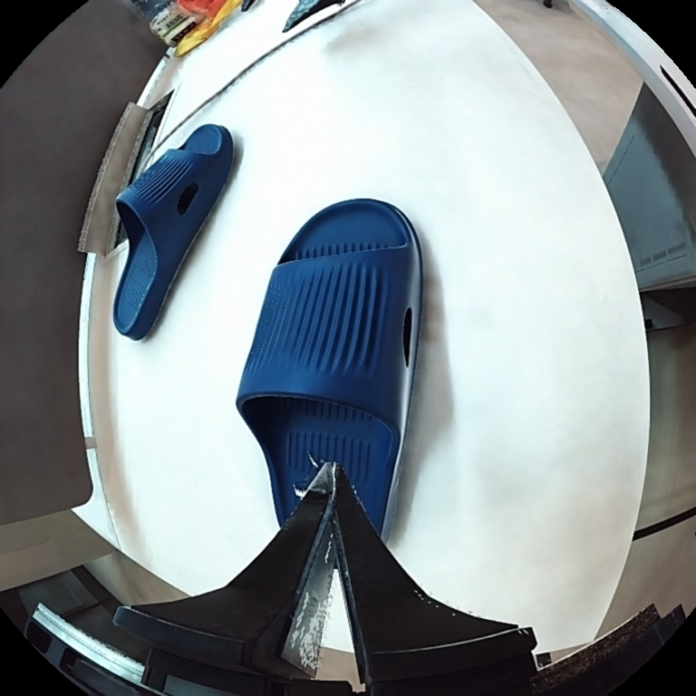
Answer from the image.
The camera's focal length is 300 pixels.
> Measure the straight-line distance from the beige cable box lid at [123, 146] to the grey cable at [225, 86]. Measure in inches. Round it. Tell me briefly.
Close to 10 inches.
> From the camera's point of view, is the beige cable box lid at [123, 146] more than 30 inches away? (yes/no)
no
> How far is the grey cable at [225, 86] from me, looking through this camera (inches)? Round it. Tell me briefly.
Roughly 12 inches from the viewpoint.
